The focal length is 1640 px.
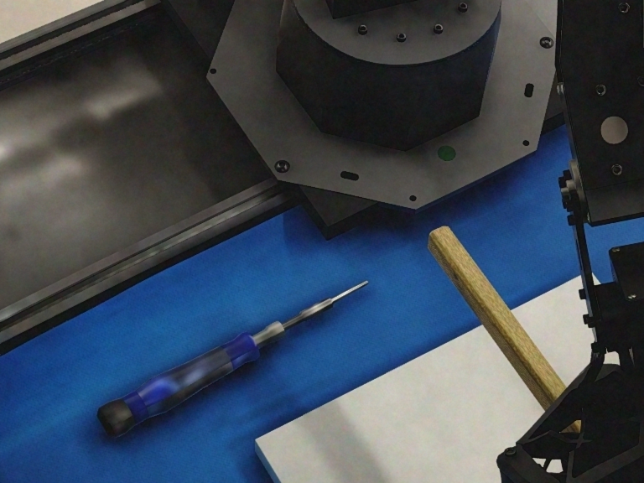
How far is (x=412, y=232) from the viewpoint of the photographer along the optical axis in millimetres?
977

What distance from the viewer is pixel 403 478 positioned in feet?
2.880

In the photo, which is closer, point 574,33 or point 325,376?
point 574,33

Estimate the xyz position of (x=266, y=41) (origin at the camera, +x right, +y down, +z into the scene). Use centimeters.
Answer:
(-3.4, -12.3, 100.9)

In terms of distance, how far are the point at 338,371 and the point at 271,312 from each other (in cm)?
5.3

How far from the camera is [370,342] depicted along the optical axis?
938 millimetres

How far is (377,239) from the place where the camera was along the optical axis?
3.193ft

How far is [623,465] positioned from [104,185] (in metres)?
0.429

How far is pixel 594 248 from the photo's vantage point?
977 millimetres

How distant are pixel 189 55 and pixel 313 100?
0.395 feet

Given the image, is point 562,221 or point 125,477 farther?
point 562,221

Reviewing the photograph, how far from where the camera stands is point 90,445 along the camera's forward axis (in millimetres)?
899

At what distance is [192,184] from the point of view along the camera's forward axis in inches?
39.12

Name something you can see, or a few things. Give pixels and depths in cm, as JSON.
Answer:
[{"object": "screwdriver", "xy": [133, 406], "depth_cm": 89.1}, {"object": "wooden hammer", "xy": [532, 376], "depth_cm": 79.8}]

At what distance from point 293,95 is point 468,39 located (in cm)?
12.3

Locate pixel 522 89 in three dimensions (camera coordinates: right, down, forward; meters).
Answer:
(0.122, -0.092, 0.998)

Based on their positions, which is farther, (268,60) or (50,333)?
(268,60)

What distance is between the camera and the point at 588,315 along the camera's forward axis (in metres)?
0.680
